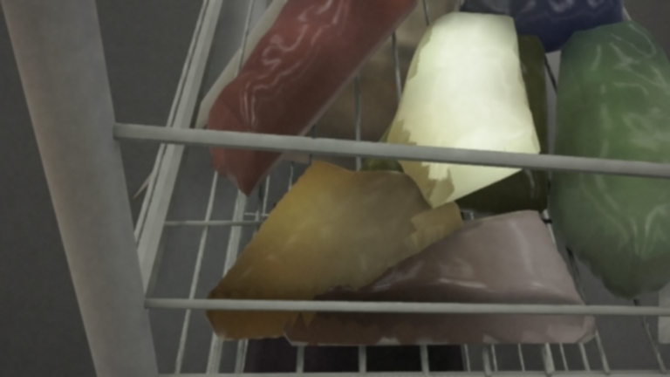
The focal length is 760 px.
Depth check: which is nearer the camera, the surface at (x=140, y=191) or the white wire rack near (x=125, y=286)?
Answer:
the white wire rack near (x=125, y=286)
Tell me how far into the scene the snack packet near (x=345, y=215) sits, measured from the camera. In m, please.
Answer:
about 0.268 m
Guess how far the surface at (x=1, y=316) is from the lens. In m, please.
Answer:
about 0.795 m
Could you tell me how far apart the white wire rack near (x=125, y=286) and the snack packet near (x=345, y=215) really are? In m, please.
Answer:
about 0.079 m
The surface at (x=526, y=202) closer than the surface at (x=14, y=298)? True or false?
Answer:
true
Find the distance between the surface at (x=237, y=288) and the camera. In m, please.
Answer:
about 0.259 m
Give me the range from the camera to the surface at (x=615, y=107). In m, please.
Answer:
about 0.325 m
